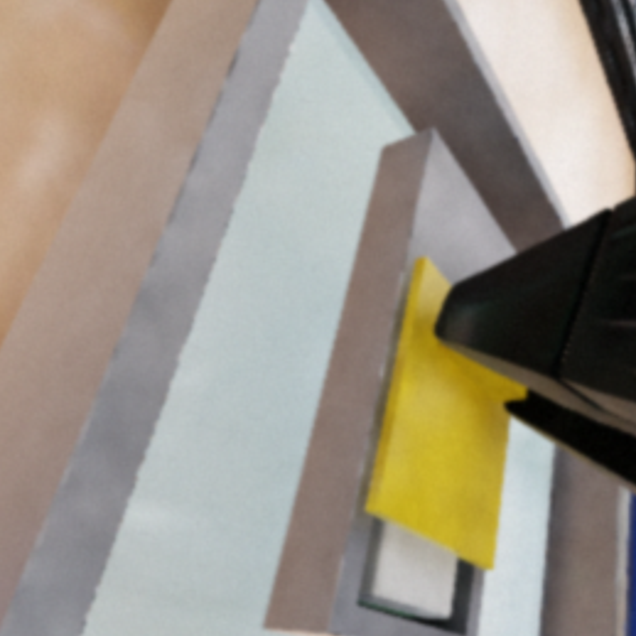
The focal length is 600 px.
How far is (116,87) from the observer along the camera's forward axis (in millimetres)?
138

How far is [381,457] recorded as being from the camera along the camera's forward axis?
0.315 ft

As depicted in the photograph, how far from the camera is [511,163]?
153mm

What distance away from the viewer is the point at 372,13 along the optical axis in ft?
0.451

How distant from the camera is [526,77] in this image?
0.310 m

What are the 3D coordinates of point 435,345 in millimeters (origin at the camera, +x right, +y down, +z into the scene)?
(23, 6, 113)

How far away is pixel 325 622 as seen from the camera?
8.3cm

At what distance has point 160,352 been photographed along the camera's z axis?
66mm

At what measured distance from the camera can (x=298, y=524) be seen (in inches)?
3.84

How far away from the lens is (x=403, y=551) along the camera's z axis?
0.099 metres
